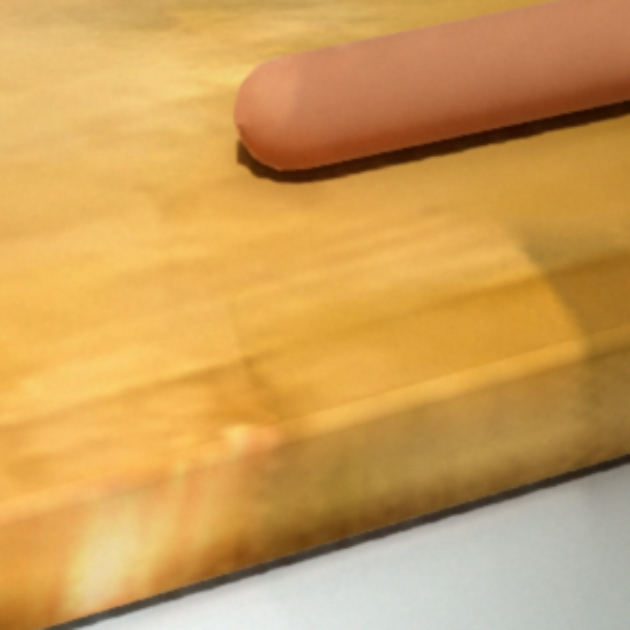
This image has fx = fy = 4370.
(1) What is the depth value of point [288, 305]?
a. 36.8 centimetres
b. 122.9 centimetres
c. 67.3 centimetres
Solution: c
(2) Could you estimate how far point [393, 311] is from the camera?
a. 67.3 centimetres
b. 160.7 centimetres
c. 104.0 centimetres
d. 43.5 centimetres
Solution: a
(3) Measure the straight-line distance from point [24, 39] to point [393, 311].
a. 9.7 centimetres
b. 6.7 centimetres
Solution: a
(4) Distance between point [444, 296] and point [384, 288] please
Solution: 0.9 centimetres
(5) Compute the depth of point [506, 346] in camera coordinates.
a. 96.7 centimetres
b. 66.6 centimetres
Solution: b
